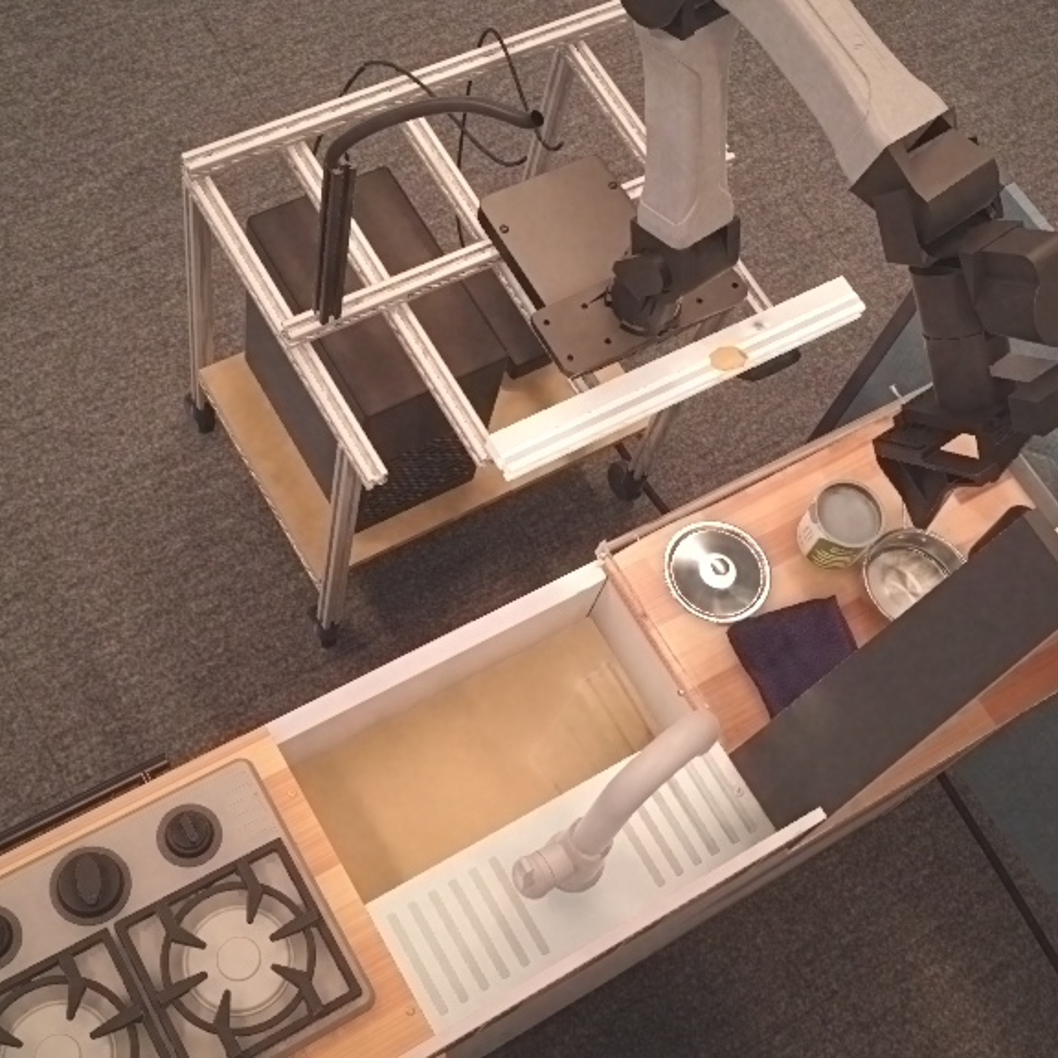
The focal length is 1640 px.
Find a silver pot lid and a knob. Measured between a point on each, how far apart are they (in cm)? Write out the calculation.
Silver pot lid: at (709, 557), depth ≈ 141.2 cm
Knob: at (83, 882), depth ≈ 118.2 cm
Gap across the image ≈ 52.7 cm
Depth gap = 141.2 - 118.2 = 23.0 cm
Total distance = √(gap across the image² + depth gap²) = √(52.7² + 23.0²) = 57.5 cm
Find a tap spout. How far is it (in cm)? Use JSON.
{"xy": [671, 759], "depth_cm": 109.6}
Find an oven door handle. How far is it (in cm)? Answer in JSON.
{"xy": [158, 763], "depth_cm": 131.6}
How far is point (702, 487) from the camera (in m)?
2.052
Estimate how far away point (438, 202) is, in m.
2.169
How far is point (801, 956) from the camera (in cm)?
182.0
